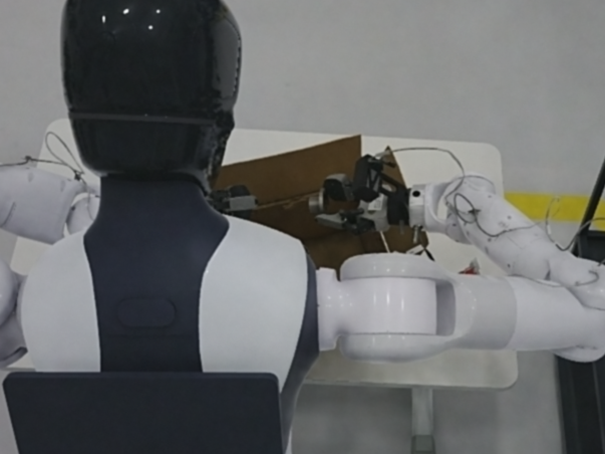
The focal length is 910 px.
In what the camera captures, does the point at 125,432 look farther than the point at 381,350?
No

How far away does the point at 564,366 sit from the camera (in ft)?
7.559

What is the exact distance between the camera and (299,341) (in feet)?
3.200

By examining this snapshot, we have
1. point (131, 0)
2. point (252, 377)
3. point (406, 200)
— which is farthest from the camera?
point (406, 200)

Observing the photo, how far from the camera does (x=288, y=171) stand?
5.556ft

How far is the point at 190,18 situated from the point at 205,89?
68mm

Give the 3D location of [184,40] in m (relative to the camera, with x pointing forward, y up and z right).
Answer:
(0.849, 0.171, -0.108)

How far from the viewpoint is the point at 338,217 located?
4.820 ft

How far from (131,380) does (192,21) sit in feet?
1.147

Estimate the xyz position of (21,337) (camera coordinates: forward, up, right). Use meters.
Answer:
(1.069, -0.128, -0.322)

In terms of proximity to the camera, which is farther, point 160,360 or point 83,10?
point 160,360

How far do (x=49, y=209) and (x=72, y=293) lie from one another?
0.447 m

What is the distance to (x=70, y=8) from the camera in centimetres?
85.4

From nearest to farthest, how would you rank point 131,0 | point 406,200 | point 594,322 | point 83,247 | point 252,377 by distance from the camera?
point 131,0 → point 252,377 → point 83,247 → point 594,322 → point 406,200

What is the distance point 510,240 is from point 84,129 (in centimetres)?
65.0

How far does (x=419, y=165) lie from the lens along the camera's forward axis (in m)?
1.996

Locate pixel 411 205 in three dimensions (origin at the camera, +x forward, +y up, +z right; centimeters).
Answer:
(142.2, 3.4, 17.3)

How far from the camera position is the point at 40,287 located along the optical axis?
986 millimetres

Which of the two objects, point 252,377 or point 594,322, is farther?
point 594,322

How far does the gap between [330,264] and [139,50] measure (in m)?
1.061

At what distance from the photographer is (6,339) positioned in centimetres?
107.6

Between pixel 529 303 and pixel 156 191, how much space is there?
0.466m

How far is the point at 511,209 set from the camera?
1309mm
